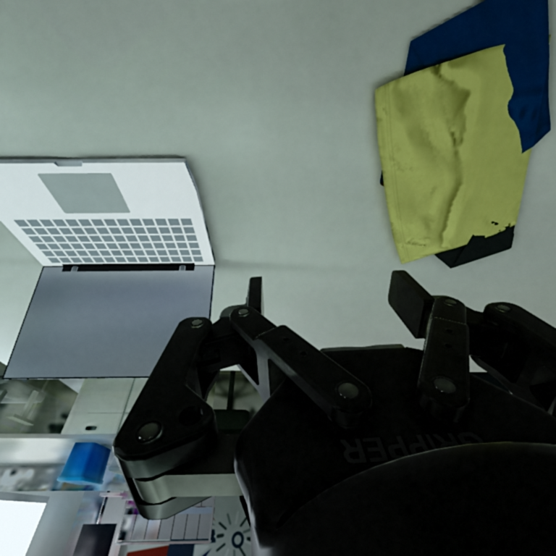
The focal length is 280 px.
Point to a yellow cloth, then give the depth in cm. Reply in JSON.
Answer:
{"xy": [465, 104], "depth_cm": 39.7}

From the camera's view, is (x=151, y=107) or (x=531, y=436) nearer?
(x=531, y=436)

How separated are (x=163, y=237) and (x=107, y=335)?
0.763 feet

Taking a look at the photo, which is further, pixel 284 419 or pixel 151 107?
pixel 151 107

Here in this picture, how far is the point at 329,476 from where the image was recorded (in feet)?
0.20

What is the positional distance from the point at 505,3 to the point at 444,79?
8.3 cm

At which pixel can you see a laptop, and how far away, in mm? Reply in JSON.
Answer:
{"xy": [90, 227], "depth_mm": 554}

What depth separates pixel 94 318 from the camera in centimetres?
59.0

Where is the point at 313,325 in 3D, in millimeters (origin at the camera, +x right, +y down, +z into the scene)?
(110, 148, 877)

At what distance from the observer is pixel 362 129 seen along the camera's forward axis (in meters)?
0.43

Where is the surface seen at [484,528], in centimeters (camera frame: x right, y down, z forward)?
(2.2, 2.7, 3.0)

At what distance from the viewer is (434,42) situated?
350 mm

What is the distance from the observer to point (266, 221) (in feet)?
1.86

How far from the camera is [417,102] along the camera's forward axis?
394mm

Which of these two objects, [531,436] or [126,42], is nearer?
[531,436]

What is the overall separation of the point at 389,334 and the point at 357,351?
0.91 m

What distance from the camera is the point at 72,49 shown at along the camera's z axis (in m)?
0.36

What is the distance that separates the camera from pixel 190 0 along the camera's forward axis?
323 millimetres

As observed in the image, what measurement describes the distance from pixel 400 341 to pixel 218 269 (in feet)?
2.22
